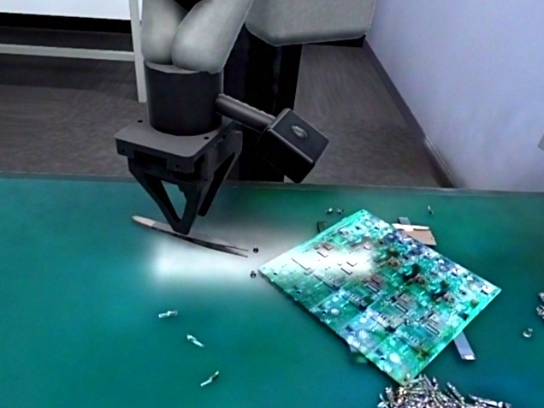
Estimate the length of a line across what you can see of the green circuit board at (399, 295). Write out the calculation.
Actual size: about 14.6 cm
Edges: (320, 231), (452, 338)
Size in the image = sqrt((452 - 320)^2 + (338 - 231)^2) = 170 px
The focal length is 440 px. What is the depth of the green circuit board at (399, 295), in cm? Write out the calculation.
Distance = focal length * actual size / size in the image = 440 * 14.6 / 170 = 37.8 cm
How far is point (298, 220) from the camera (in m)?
0.45
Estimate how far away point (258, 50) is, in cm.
68.4
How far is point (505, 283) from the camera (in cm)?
38.6
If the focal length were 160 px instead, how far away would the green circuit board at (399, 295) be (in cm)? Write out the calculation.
Distance = focal length * actual size / size in the image = 160 * 14.6 / 170 = 13.7 cm
